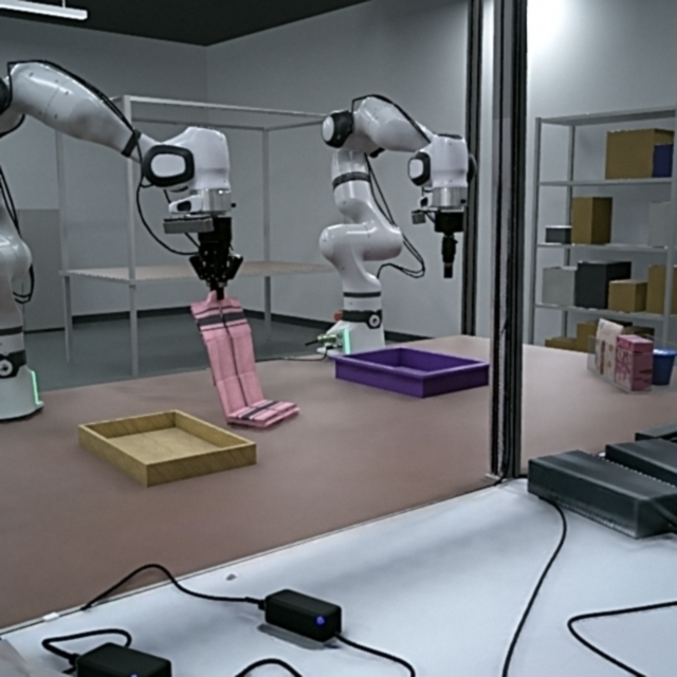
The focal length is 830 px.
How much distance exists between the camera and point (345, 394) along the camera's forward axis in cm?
206.9

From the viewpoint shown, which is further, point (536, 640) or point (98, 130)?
point (98, 130)

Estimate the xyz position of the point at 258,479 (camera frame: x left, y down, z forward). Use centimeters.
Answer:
(13.5, 23.9, 140.8)

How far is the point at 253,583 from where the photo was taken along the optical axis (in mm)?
1019

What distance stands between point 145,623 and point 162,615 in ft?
0.080

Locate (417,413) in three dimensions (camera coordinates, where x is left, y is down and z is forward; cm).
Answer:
(-17.8, 16.8, 187.2)

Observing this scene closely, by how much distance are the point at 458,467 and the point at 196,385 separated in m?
0.915

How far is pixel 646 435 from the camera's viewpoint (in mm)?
1598

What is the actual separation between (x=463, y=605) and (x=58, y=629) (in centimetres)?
45.4

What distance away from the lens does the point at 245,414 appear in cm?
175.0

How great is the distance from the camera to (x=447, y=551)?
111.4cm

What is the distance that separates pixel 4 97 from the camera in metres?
1.675

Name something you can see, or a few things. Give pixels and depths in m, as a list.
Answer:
- box (203,446): 1.588 m
- power supply (624,501): 1.160 m
- power brick (323,620): 0.871 m
- tub (415,366): 2.362 m
- hand towel (238,355): 1.827 m
- clear container (629,369): 2.073 m

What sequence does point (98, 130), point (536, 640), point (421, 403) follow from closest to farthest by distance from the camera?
point (536, 640)
point (98, 130)
point (421, 403)

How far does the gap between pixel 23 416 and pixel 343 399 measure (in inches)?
28.57

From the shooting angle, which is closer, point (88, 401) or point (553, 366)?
point (88, 401)

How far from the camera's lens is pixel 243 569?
1.059 metres

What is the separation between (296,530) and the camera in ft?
3.882
